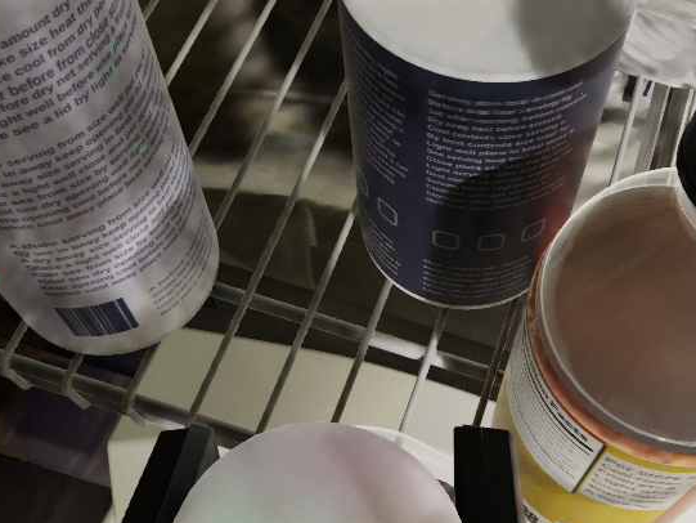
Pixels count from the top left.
Am I to the right of the dark blue canister at 486,220, meaning I should slide left?
Options: No | Yes
Answer:
No
